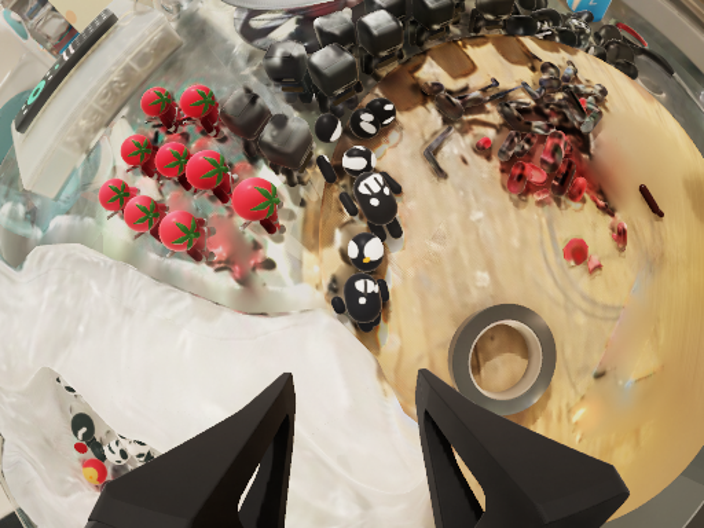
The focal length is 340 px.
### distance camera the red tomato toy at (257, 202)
0.178 m

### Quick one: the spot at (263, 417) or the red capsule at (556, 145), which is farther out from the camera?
the red capsule at (556, 145)

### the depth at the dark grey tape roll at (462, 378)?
0.160 m

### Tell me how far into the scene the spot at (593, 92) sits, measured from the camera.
0.194 m

